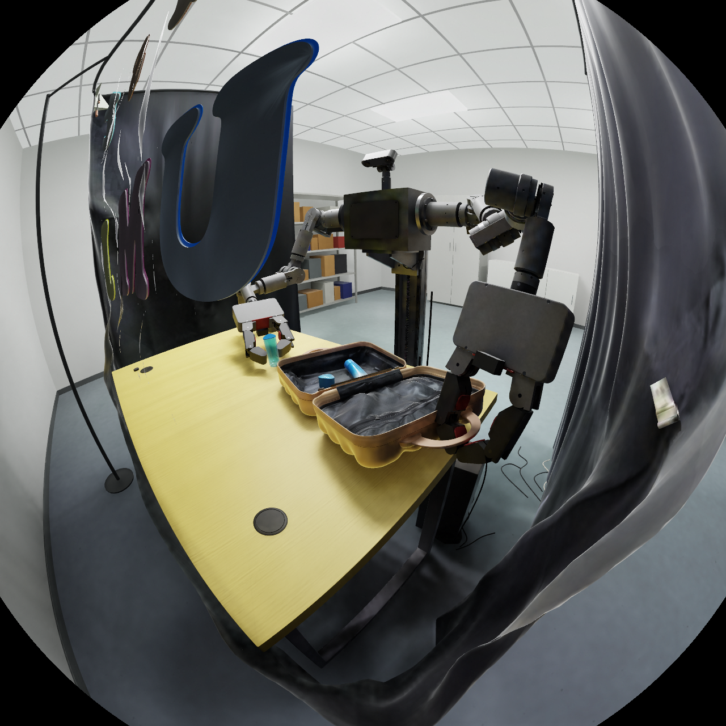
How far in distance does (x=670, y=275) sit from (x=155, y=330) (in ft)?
6.128

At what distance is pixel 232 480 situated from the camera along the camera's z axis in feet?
1.599

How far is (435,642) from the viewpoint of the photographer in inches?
25.90

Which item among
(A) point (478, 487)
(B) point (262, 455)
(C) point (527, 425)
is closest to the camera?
(B) point (262, 455)

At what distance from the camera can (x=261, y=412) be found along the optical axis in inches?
27.46

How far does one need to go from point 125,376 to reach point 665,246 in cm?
149.4

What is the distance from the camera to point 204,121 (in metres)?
1.118

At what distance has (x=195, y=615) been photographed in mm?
699

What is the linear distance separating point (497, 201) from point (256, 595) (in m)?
0.666

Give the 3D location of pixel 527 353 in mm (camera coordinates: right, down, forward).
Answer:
(227, -14, 369)

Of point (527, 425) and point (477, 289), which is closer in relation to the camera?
point (477, 289)

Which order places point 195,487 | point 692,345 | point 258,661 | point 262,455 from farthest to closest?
1. point 262,455
2. point 195,487
3. point 258,661
4. point 692,345

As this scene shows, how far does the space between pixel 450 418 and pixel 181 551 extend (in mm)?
703

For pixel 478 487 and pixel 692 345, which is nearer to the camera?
pixel 692 345

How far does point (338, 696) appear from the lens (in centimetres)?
24.9

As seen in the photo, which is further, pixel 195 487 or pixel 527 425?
pixel 527 425

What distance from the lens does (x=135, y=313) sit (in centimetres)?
119.1

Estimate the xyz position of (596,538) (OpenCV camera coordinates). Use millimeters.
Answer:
(303, 228, 254)

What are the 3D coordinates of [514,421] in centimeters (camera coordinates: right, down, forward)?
(21.3, 8.3, 37.7)

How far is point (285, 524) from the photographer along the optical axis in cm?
40.6

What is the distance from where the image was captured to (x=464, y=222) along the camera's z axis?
90.0 cm

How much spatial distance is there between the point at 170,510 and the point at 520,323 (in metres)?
0.645

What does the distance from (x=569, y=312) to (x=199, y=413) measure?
81.0 cm
